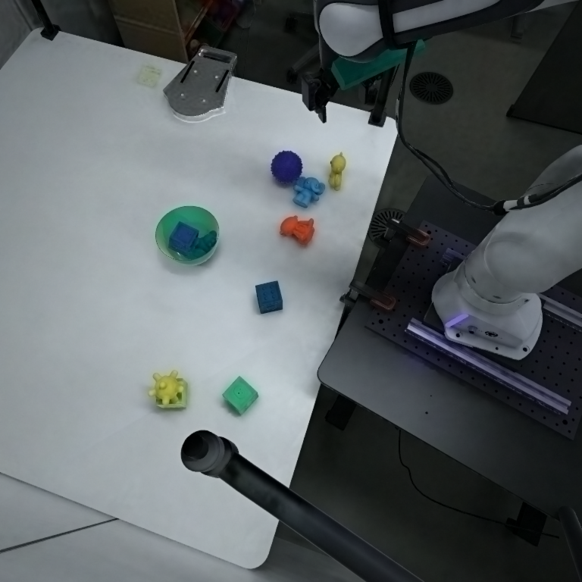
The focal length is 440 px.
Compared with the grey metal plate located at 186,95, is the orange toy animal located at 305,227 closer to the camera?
Yes.
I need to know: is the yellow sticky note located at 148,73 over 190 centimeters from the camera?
No.
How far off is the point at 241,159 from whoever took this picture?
~124.8 centimeters.
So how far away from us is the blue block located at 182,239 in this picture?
~107.2 centimeters.
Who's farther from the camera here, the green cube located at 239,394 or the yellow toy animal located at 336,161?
The yellow toy animal.
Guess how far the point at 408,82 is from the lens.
~222.0 centimeters.
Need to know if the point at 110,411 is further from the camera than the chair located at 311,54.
No.
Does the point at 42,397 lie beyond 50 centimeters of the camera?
Yes.
